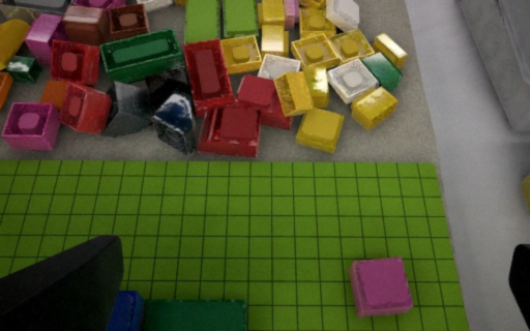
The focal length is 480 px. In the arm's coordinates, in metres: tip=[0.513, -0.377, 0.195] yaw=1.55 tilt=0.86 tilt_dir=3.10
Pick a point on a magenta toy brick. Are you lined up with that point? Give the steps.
Magenta toy brick: at (390, 289)
Spot straight below the gripper: below the image
Error right in the image ≈ 0.068 m
Error up in the image ≈ 0.048 m
Image right, in the arm's axes = (cos(yaw), sin(yaw)) = (cos(1.55), sin(1.55)) = (0.021, 1.000)
Image up, in the arm's axes = (-sin(yaw), cos(yaw)) = (-1.000, 0.021)
Move = error right × image right + error up × image up = 0.068 × (0.021, 1.000) + 0.048 × (-1.000, 0.021) = (-0.047, 0.069) m
Target = tip + move = (0.513, -0.377) + (-0.047, 0.069) = (0.466, -0.308) m
Distance to move = √((-0.047)² + 0.069²) = 0.083 m
Lined up (within 0.02 m)? 0.083 ≥ 0.02, so no
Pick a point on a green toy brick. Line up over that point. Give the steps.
Green toy brick: at (384, 77)
Spot straight below the gripper: below the image
Error right in the image ≈ 0.085 m
Error up in the image ≈ 0.233 m
Image right, in the arm's axes = (cos(yaw), sin(yaw)) = (cos(1.55), sin(1.55)) = (0.021, 1.000)
Image up, in the arm's axes = (-sin(yaw), cos(yaw)) = (-1.000, 0.021)
Move = error right × image right + error up × image up = 0.085 × (0.021, 1.000) + 0.233 × (-1.000, 0.021) = (-0.231, 0.090) m
Target = tip + move = (0.513, -0.377) + (-0.231, 0.090) = (0.282, -0.287) m
Distance to move = √((-0.231)² + 0.090²) = 0.248 m
Lined up to begin with (within 0.02 m)? 0.248 ≥ 0.02, so no
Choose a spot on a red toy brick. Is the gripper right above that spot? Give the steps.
Red toy brick: at (76, 60)
Spot straight below the gripper: below the image
Error right in the image ≈ -0.170 m
Error up in the image ≈ 0.230 m
Image right, in the arm's axes = (cos(yaw), sin(yaw)) = (cos(1.55), sin(1.55)) = (0.021, 1.000)
Image up, in the arm's axes = (-sin(yaw), cos(yaw)) = (-1.000, 0.021)
Move = error right × image right + error up × image up = -0.170 × (0.021, 1.000) + 0.230 × (-1.000, 0.021) = (-0.234, -0.165) m
Target = tip + move = (0.513, -0.377) + (-0.234, -0.165) = (0.279, -0.542) m
Distance to move = √((-0.234)² + (-0.165)²) = 0.286 m
Lined up (within 0.02 m)? 0.286 ≥ 0.02, so no
